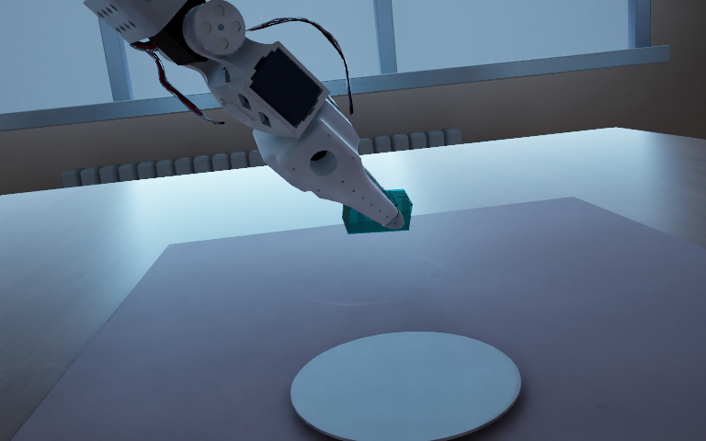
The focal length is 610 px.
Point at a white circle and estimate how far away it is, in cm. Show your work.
Pixel: (416, 401)
Edges: (291, 386), (521, 386)
Span in pixels = 521 - 291 = 230 px
True span ≈ 8.9 cm
Depth = focal length × true span / span in pixels = 610 × 8.9 / 230 = 23.6 cm
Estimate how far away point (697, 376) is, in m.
0.227
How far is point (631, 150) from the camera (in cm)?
76.7
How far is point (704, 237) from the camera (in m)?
0.393
